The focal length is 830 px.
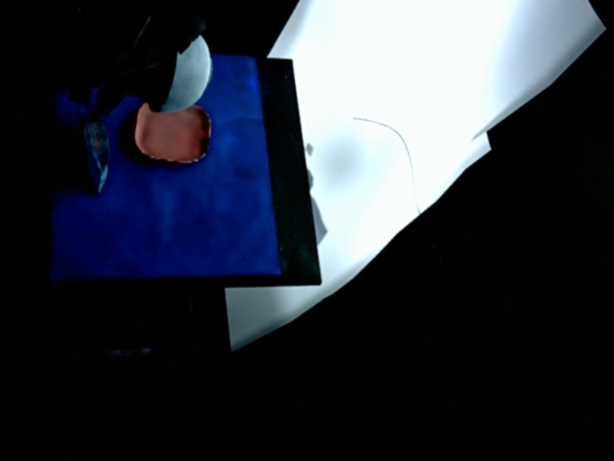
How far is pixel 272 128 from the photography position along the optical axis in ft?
5.258

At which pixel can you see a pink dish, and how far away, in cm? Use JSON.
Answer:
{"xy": [161, 137], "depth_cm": 153.4}

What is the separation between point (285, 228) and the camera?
4.949 ft

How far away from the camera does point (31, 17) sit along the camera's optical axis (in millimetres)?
1306

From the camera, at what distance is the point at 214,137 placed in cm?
156.1

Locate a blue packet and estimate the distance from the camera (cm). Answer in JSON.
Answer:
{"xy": [97, 150], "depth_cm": 141.1}

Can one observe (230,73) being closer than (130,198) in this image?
No

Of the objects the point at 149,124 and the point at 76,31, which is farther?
the point at 149,124

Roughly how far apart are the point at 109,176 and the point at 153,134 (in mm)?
118

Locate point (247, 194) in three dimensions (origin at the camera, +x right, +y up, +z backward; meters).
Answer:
(-0.109, 0.065, -1.521)

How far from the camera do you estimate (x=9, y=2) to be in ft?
4.274

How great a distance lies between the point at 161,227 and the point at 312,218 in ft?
0.905

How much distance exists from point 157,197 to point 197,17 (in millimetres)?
425

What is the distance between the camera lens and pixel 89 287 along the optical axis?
1377 mm

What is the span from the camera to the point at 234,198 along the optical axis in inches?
59.49

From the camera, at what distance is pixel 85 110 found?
147.2 cm

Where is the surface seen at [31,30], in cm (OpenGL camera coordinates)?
(-43.1, 31.4, -131.2)

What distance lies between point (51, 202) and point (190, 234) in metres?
0.241

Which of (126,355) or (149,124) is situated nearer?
(149,124)
